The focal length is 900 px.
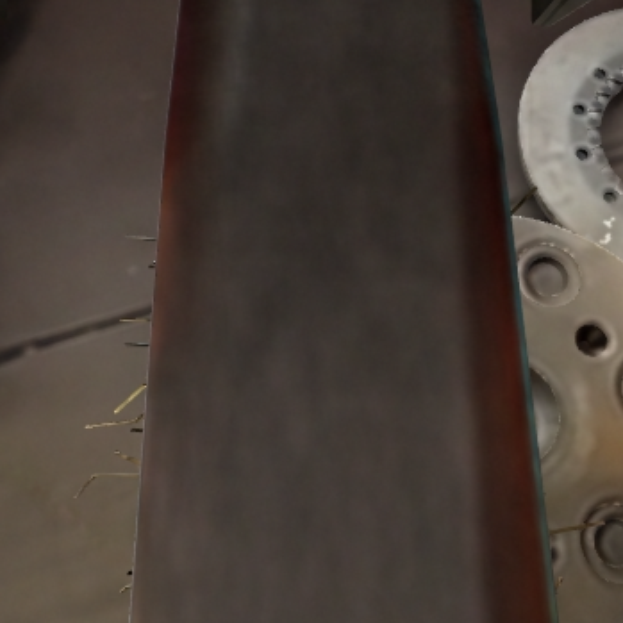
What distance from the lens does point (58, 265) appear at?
0.28 m

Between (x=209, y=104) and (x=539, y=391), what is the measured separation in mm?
158

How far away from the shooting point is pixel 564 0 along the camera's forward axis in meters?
0.13

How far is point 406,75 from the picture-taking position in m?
0.10

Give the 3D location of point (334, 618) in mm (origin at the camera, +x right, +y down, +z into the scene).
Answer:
(2, 26, 81)

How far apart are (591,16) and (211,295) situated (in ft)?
0.88

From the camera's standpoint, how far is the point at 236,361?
0.09 metres

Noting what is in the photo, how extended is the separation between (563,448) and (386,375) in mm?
151

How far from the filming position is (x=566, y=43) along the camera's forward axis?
0.989 ft

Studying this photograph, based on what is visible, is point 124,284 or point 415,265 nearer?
point 415,265

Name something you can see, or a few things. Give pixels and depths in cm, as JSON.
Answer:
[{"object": "wire brush", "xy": [368, 277], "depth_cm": 9.1}]

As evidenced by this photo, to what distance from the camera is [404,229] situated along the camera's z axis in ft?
0.31

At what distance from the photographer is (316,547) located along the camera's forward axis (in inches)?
3.25

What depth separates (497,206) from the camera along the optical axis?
9.5 centimetres

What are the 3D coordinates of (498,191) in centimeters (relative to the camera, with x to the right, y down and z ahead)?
(2.0, -1.3, 9.6)

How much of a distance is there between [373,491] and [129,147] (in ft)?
0.75
